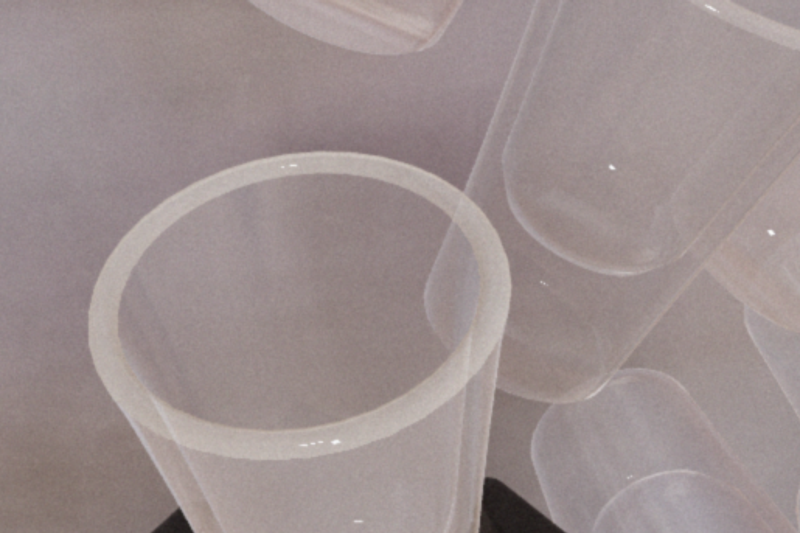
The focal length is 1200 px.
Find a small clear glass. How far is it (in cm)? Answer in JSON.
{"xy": [325, 373], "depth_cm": 12.1}
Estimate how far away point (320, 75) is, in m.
0.132
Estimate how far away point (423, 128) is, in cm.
13.9
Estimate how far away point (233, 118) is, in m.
0.133
